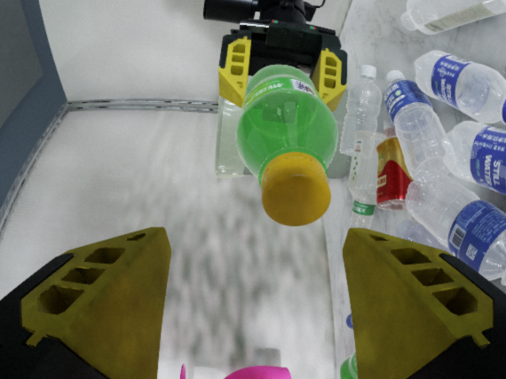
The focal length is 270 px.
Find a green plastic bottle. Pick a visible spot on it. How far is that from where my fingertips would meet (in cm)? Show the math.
Where the fingertips would meet: pixel (257, 233), depth ≈ 10.0 cm
Green plastic bottle: pixel (270, 116), depth ≈ 12.8 cm
Forward = object depth − fingertip depth = 12.8 − 10.0 = 2.8 cm
Right of the fingertips ≈ 0.6 cm
Down from the fingertips ≈ -5.6 cm
Distance = √(forward² + right² + down²) = √(2.8² + 0.6² + (-5.6)²) = 6.3 cm
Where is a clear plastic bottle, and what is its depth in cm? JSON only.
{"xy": [359, 114], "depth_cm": 41.4}
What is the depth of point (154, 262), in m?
0.082
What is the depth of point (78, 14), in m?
0.534
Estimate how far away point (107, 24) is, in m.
0.589
